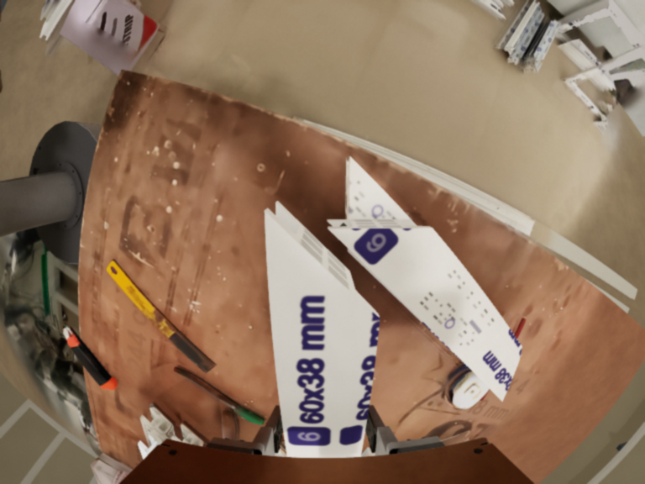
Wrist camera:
(1) From the viewpoint of this shot, is the white profile near column 318, row 393 under 8 centimetres away?
Solution: No
(2) For the log: distance between the white frames near column 587, row 65 and the surface at column 326, row 268?
Solution: The white frames near column 587, row 65 and the surface at column 326, row 268 are 184.5 centimetres apart.
(3) How far is it from the yellow handled blade near column 139, row 298 over to the white profile near column 318, row 393?
Solution: The 3D distance between the yellow handled blade near column 139, row 298 and the white profile near column 318, row 393 comes to 26.1 centimetres.
(4) Say which is nearer to the lens: the white frames near column 587, row 65 or the yellow handled blade near column 139, row 298.
Solution: Of the white frames near column 587, row 65 and the yellow handled blade near column 139, row 298, the shallower in depth is the yellow handled blade.
(5) Is the surface at column 319, row 254 nearer than 30 centimetres to the camera or not?
Solution: Yes
(6) I need to know which of the surface at column 326, row 268 and the surface at column 457, row 381 is farther from the camera.
Solution: Ranking the surface at column 326, row 268 and the surface at column 457, row 381 by depth, the farther comes out as the surface at column 457, row 381.
